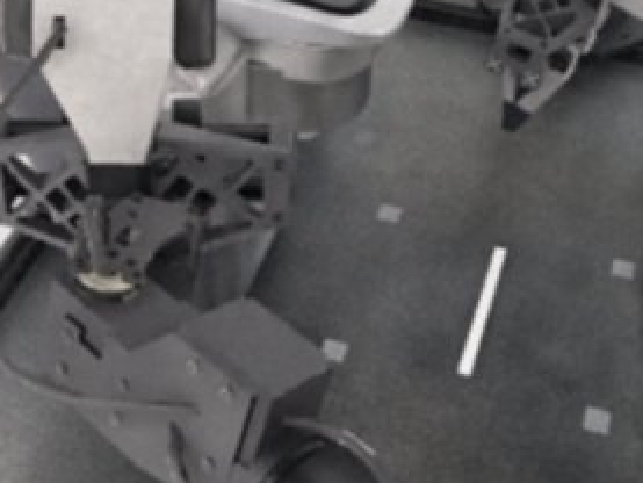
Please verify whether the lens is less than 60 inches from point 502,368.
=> Yes.
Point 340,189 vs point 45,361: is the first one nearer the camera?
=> No.
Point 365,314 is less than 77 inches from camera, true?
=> Yes.
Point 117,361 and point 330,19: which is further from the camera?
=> Point 330,19.
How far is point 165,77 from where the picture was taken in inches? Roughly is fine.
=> Approximately 17 inches.
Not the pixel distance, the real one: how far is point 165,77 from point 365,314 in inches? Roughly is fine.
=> Approximately 22 inches.
